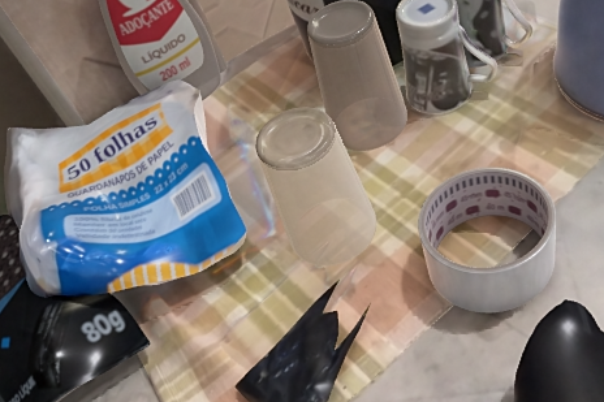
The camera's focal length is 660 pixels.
**Check whether the width of the translucent beige cup at (333, 198) is under 10 centimetres. (Y/N)**
Y

**Check whether the width of the packing tape roll at (462, 204) is under 4 centimetres. (Y/N)**
N

**What is the length of the translucent beige cup at (333, 198) at its widest or tallest, whichever is longer?**
I'd guess 11.4 centimetres.

**Estimate depth: the jagged black plastic scrap at (296, 379).**
That's 43.2 centimetres.

